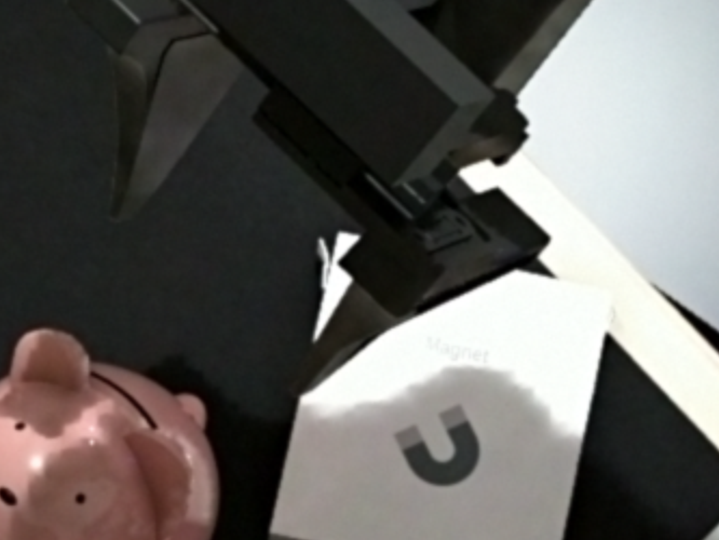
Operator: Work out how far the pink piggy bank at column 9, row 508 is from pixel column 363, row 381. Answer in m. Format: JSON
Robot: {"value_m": 0.15}
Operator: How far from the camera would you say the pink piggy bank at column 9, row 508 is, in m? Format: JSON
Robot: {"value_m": 1.13}
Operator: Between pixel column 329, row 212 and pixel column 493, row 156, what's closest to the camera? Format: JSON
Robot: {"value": "pixel column 493, row 156"}
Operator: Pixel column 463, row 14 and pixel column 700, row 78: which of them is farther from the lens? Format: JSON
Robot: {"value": "pixel column 700, row 78"}
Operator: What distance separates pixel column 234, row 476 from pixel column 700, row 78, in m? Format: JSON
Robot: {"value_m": 0.20}
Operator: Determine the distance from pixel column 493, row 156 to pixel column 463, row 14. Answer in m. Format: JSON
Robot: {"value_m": 0.06}
